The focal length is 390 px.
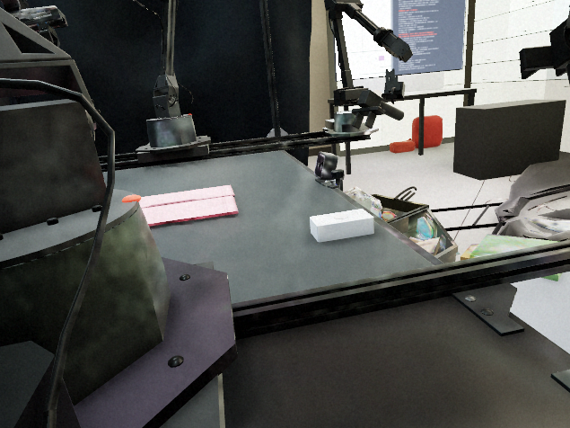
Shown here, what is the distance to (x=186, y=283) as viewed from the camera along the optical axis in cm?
27.5

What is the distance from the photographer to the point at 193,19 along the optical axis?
46.41 inches

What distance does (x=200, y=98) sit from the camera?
125.1cm

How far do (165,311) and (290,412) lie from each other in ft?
0.307

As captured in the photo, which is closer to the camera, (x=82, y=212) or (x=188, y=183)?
(x=82, y=212)

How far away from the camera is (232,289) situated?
0.358m

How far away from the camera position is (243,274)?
0.384 meters

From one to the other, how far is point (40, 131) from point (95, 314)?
95 mm

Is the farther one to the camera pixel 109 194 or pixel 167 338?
pixel 167 338

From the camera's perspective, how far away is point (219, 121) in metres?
1.289

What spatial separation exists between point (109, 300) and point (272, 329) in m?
0.136

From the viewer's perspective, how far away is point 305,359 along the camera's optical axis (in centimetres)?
26.0

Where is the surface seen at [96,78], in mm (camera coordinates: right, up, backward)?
(-559, 401, -1146)

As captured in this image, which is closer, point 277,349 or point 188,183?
point 277,349

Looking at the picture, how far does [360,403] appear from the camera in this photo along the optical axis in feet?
0.723

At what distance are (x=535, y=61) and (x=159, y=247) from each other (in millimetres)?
537

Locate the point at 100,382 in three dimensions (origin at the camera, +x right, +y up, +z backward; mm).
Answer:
(-88, -80, -185)
